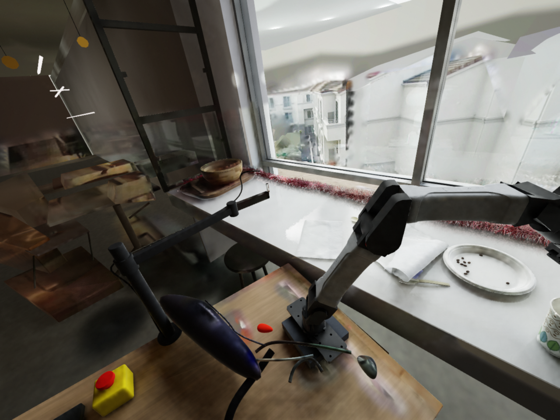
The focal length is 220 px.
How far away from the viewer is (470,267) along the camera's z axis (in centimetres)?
72.1

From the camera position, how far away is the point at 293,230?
104.4cm

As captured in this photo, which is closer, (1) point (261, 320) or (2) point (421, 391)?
(2) point (421, 391)

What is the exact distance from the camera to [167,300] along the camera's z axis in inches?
28.33

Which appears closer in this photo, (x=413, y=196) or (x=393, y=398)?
(x=413, y=196)

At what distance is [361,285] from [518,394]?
0.40 m

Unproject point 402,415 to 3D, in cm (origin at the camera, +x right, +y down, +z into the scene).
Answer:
(26.9, 45.3, 47.6)

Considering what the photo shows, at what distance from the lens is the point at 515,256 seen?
743 mm

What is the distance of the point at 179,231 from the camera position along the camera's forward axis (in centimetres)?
64.4

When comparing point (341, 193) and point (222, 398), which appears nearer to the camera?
point (222, 398)

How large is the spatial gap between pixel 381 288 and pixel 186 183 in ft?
5.13

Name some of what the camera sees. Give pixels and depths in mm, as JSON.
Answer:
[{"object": "wooden bowl", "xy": [220, 173], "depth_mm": 1600}, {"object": "white plate", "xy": [493, 269], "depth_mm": 704}, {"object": "emergency stop box", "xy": [109, 393], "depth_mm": 530}, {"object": "white paper towel", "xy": [325, 236], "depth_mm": 965}, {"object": "wooden tray", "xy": [201, 190], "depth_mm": 1630}]

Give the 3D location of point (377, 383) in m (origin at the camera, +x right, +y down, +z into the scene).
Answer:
(0.240, 0.427, 0.530)

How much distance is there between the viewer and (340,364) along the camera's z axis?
576 mm

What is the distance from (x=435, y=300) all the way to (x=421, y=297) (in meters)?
0.03

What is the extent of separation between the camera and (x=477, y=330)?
1.811ft

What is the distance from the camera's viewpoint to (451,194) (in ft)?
1.23

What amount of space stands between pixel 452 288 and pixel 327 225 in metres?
0.51
